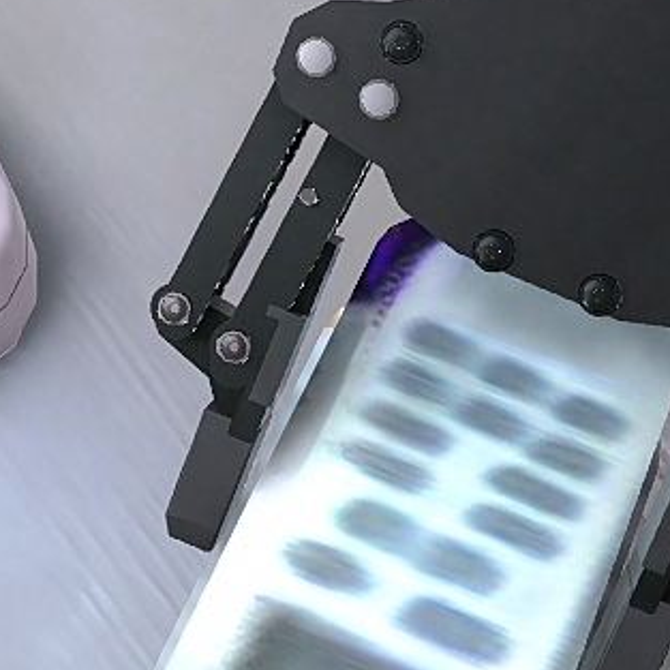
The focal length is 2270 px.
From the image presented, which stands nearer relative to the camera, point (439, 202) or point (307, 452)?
point (439, 202)

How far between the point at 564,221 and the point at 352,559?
0.056 m

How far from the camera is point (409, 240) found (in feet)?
1.171

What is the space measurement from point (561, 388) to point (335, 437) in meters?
0.038

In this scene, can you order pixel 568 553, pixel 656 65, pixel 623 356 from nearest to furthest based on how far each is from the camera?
pixel 656 65 < pixel 568 553 < pixel 623 356

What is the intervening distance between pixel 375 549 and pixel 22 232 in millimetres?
138

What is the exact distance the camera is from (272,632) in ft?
1.018

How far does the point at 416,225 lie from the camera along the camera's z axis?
35.9 centimetres

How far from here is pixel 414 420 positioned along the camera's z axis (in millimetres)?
336

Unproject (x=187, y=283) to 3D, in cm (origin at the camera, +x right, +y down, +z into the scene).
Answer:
(-2.1, -0.7, 31.8)

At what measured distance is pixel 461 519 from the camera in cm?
32.7

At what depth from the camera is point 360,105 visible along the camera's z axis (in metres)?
0.308

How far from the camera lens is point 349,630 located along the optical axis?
313 mm

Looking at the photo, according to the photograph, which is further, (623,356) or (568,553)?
(623,356)

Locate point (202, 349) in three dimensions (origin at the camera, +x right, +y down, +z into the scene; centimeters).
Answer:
(-1.9, 0.2, 32.3)

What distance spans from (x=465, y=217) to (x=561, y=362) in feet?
0.155

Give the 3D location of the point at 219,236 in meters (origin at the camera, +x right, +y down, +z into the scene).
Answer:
(-0.016, -0.014, 0.317)

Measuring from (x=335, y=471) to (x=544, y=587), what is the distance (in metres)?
0.034

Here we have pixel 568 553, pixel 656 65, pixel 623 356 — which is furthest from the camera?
pixel 623 356

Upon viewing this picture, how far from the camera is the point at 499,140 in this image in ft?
1.009

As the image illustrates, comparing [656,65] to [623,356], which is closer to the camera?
[656,65]

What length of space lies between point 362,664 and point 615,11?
3.74 inches

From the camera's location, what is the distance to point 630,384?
1.142 ft
